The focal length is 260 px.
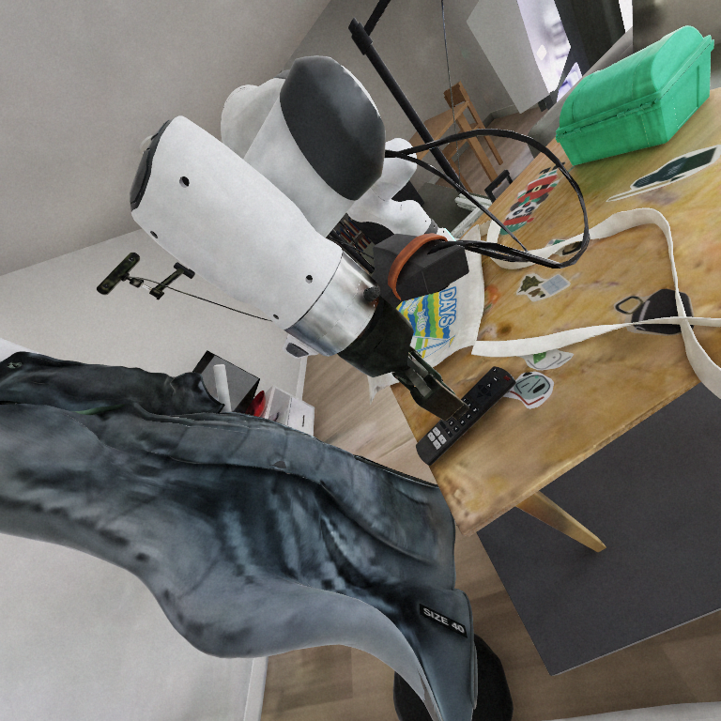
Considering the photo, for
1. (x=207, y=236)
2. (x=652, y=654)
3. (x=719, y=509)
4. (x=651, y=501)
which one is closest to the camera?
(x=207, y=236)

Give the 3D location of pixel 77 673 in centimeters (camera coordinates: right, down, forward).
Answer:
(-120.5, 133.3, 111.6)

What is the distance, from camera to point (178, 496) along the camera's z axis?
0.903 ft

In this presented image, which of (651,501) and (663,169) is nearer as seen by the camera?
(663,169)

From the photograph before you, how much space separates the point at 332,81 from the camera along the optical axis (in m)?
0.184

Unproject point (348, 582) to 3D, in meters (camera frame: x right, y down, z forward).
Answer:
(-0.017, 0.314, 0.371)

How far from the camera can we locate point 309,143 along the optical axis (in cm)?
19.6

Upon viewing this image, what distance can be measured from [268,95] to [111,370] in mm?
373

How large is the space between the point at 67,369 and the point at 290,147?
34.1 centimetres

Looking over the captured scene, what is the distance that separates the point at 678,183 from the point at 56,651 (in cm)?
235.0

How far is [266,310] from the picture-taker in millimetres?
209

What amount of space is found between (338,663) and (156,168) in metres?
1.905

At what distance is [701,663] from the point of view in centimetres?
62.9

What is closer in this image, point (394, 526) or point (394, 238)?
point (394, 238)

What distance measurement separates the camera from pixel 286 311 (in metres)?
0.201

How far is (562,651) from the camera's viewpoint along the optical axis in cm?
52.4

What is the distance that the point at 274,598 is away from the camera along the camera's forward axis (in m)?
0.270
